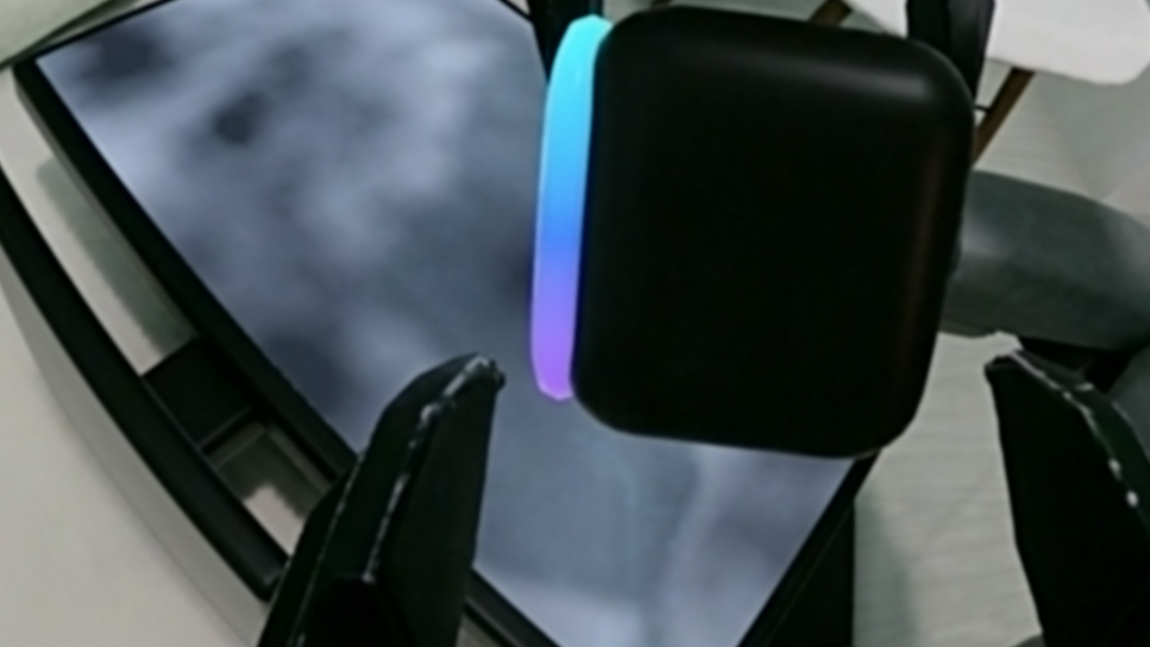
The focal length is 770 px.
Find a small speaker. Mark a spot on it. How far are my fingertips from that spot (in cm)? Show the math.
Where the fingertips would meet: at (749, 353), depth ≈ 12.0 cm
Small speaker: at (685, 219), depth ≈ 11.9 cm
Forward = object depth - fingertip depth = 11.9 - 12.0 = -0.1 cm
Right of the fingertips ≈ -1.0 cm
Down from the fingertips ≈ -2.1 cm
Straight-line distance = √(forward² + right² + down²) = √((-0.1)² + (-1.0)² + (-2.1)²) = 2.3 cm
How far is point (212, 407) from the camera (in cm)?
22.4
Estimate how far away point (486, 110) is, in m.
0.331
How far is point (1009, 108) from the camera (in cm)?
78.8
